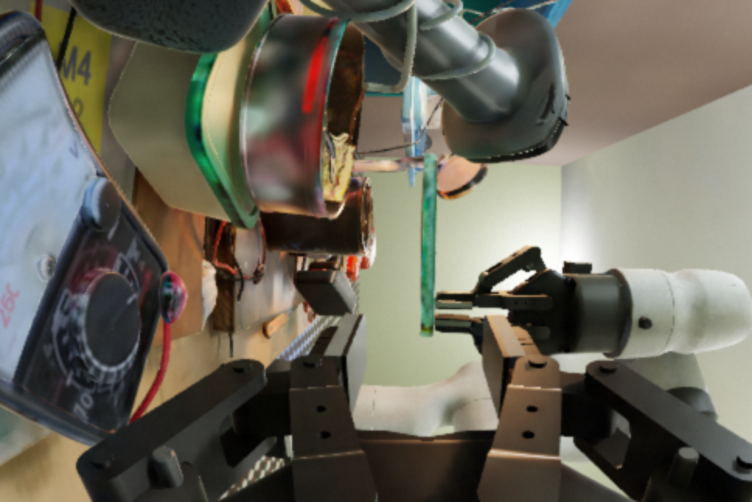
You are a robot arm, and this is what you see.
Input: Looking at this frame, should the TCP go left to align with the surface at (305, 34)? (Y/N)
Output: Y.
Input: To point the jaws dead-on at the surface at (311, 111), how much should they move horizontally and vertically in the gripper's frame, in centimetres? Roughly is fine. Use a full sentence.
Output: The gripper should go 6 centimeters to the left and 9 centimeters up.
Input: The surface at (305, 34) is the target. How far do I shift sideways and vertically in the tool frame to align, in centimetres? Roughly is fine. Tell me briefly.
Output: Move 7 centimeters to the left and 14 centimeters up.
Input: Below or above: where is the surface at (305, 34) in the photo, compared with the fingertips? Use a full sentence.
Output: In the photo, the surface at (305, 34) is above the fingertips.
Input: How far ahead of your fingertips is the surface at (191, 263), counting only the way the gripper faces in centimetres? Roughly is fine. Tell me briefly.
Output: Something like 16 centimeters.
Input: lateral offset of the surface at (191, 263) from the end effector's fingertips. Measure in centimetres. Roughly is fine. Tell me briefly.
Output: From here, 18 centimeters to the left.
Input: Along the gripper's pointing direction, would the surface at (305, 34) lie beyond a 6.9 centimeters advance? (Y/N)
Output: Y.
